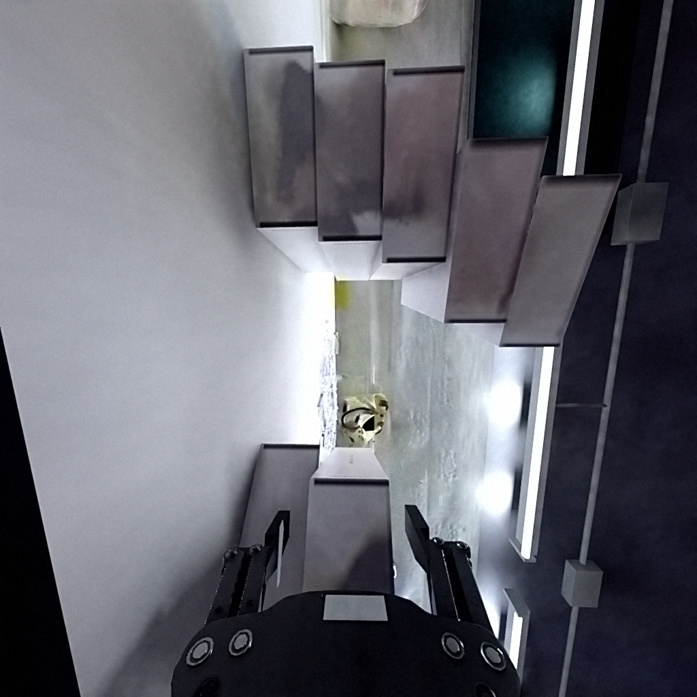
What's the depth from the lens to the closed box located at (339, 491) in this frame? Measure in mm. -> Roughly 126 mm.
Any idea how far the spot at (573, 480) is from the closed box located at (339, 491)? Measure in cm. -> Roughly 127.9 cm.
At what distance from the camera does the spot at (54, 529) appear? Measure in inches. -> The camera is 2.1 in from the spot at (54, 529).
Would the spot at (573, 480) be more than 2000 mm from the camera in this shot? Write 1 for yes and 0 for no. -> 0
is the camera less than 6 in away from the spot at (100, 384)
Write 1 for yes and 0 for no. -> 1
